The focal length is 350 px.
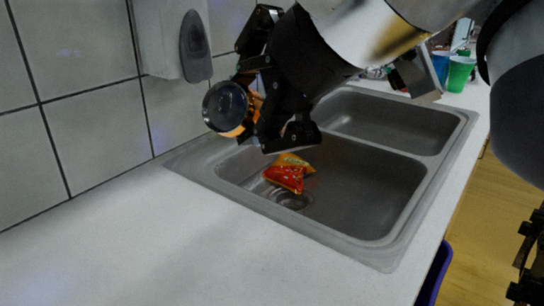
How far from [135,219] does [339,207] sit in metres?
0.49

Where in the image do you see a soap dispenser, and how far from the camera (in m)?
(188, 47), 0.696 m

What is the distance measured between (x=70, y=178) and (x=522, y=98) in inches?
28.97

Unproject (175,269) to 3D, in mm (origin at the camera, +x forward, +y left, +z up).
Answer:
(549, 151, -182)

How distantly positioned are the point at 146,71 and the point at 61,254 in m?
0.39

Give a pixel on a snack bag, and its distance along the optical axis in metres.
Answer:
(286, 169), 0.990 metres

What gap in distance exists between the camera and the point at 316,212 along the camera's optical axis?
0.88m

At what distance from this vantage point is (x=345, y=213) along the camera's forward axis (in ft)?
2.88

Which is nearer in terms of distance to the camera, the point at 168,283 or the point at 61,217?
the point at 168,283

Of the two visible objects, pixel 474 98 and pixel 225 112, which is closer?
pixel 225 112

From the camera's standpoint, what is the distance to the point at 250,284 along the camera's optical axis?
0.53m

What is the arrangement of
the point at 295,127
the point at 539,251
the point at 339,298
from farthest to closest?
the point at 539,251 > the point at 339,298 > the point at 295,127

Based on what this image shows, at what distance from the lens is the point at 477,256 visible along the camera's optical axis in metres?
1.76

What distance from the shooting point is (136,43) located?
2.361ft

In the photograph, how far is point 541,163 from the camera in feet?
0.54

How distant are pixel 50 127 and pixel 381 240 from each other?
62.2 cm

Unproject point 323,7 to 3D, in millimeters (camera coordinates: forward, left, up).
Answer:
(214, -31, 89)

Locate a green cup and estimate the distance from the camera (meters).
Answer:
(457, 76), 1.268 meters

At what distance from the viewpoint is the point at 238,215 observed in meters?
0.67

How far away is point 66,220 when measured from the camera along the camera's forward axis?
0.65m
